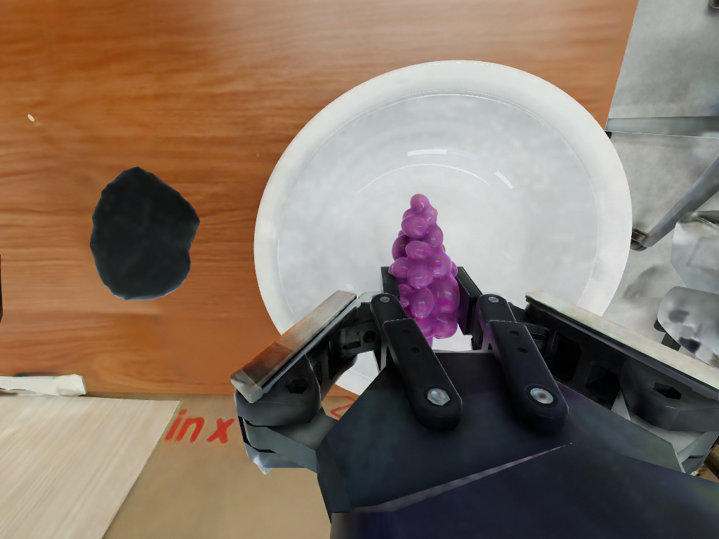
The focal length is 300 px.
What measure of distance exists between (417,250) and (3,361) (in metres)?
0.45

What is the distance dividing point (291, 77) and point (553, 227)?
196 mm

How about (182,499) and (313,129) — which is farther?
(182,499)

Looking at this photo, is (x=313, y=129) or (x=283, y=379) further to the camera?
(x=313, y=129)

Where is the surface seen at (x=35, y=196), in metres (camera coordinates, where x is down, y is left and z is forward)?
(-0.059, 0.262, 0.241)

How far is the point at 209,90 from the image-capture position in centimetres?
20.5

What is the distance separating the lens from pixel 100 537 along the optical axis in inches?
9.11

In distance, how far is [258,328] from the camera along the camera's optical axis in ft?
0.92

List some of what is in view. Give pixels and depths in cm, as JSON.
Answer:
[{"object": "masking tape", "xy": [59, 387], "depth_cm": 31.7}, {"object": "purple grapes", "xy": [418, 231], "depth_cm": 14.2}]

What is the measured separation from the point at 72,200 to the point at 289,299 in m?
0.21

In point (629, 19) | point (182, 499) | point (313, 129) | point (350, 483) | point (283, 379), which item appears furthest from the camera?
point (182, 499)

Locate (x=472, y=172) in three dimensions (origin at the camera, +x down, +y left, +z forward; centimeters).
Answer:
(-6.6, -7.7, 20.4)

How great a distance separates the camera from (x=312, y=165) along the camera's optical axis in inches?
6.23

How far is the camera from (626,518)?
3.3 cm

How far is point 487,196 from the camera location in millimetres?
211

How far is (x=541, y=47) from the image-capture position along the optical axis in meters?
0.19

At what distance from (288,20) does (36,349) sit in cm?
39.0

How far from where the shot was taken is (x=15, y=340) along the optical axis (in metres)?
0.30
